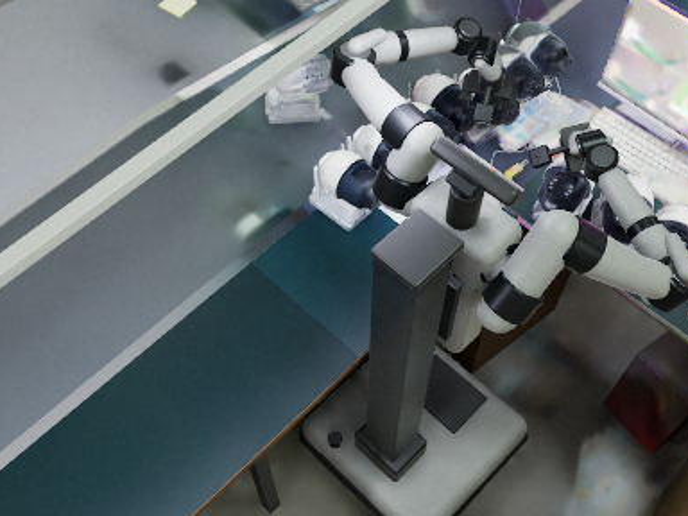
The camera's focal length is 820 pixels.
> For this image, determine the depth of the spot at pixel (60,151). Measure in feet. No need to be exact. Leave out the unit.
7
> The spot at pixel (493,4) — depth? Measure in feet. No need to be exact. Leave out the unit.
8
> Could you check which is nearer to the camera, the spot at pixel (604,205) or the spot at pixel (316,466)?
spot at pixel (604,205)
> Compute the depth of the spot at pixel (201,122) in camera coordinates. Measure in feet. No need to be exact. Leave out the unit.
4
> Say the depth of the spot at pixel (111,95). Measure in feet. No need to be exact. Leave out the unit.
8
